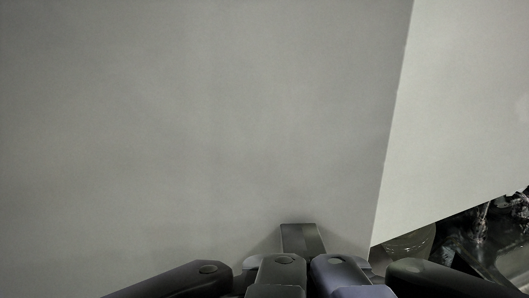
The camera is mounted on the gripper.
How far is the surface at x=439, y=29 from the end of the gripper fingers (millimetres)?
=> Distance is 238 millimeters.
teleop check: sideways distance from claw to the surface at x=475, y=85 (millimetres)?
=> Roughly 159 millimeters right.
how much to move the arm left or right and up or down so it lines up with the surface at x=430, y=57
In millimetres, please.
=> Move 109 millimeters right and 69 millimeters up to align with the surface at x=430, y=57.
How far does the camera sit from the surface at x=475, y=85 (millimetres)?
=> The camera is 395 millimeters from the surface at x=475, y=85.
To line the tool tip up with the surface at x=475, y=85, do you move up or down in the image?
=> The answer is up.
Report the distance the surface at x=430, y=57 lies ahead of the fingertips along the gripper's heading. In millimetres, please.
=> About 198 millimeters.
